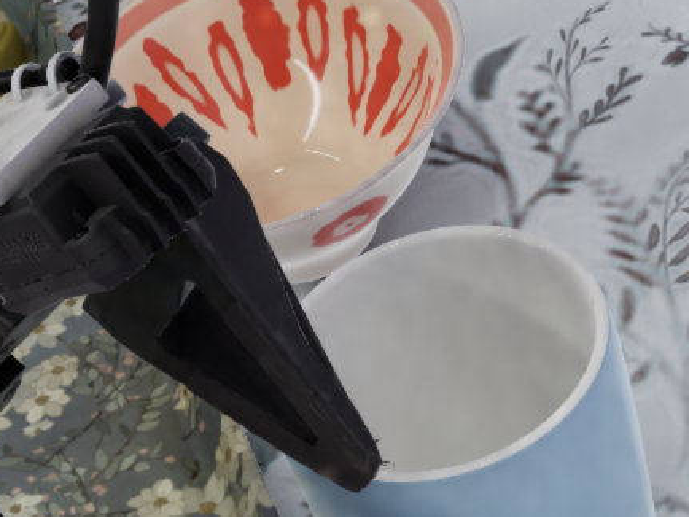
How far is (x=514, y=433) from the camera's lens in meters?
0.935

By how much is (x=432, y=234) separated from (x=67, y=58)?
17.0 centimetres

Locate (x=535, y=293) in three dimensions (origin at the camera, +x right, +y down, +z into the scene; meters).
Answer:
(0.046, 0.009, 0.896)

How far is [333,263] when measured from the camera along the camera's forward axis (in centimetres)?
105.1

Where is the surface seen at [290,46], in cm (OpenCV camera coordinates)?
(-1.6, -6.2, 108.0)

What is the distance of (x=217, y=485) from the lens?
999 mm

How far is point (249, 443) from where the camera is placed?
1018 millimetres

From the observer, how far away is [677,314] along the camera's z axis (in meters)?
1.012

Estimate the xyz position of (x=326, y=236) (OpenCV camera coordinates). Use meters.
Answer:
(-0.005, -0.006, 1.010)

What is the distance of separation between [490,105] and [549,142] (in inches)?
1.05

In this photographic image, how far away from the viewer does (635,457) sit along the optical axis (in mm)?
874

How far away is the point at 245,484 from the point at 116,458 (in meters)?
0.052

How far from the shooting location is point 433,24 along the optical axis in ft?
3.406

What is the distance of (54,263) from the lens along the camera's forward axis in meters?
0.715

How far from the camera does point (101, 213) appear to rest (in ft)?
2.330
